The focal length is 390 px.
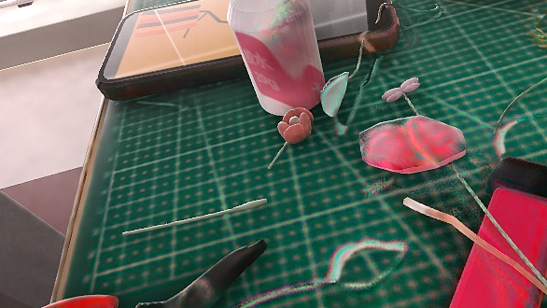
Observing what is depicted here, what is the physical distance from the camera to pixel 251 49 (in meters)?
0.16

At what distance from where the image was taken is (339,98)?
173 mm

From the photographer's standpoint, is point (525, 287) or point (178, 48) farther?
point (178, 48)

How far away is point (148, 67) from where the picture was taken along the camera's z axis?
21.8cm

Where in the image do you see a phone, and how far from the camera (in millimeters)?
[162, 34], 237 millimeters

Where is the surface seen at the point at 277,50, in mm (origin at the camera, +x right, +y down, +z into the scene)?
(3, -40, 156)

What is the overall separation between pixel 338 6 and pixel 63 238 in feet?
1.93

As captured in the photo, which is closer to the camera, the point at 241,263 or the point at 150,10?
the point at 241,263

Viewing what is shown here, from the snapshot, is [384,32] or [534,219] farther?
[384,32]

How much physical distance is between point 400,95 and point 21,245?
55.9cm

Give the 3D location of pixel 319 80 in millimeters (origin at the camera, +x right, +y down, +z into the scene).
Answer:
(22, -33, 177)

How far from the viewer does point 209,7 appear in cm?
24.5

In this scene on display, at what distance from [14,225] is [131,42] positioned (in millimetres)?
433

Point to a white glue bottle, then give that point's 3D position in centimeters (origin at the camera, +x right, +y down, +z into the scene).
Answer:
[277, 82], at (0.3, -3.0, 16.8)

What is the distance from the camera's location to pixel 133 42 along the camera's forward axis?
239 millimetres

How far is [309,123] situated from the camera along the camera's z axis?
0.17 metres

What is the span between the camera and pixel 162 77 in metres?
0.21

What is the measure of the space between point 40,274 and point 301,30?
567 mm

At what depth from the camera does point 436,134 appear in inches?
5.19
